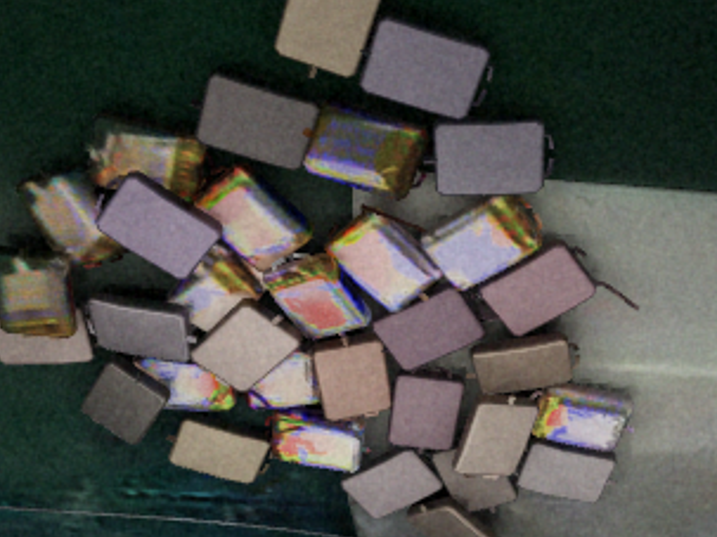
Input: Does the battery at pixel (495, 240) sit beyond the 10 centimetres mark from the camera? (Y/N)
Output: Y
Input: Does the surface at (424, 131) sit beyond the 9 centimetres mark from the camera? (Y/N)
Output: Y
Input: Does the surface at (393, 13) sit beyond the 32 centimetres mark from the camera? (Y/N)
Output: N
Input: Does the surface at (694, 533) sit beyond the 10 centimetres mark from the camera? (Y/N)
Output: Y
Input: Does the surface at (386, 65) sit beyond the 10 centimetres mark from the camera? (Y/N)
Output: Y
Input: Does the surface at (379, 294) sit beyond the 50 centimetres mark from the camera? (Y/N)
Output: N
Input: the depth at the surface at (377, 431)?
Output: Its depth is about 26.8 centimetres.
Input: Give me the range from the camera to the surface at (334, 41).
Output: 20.3 centimetres or so.
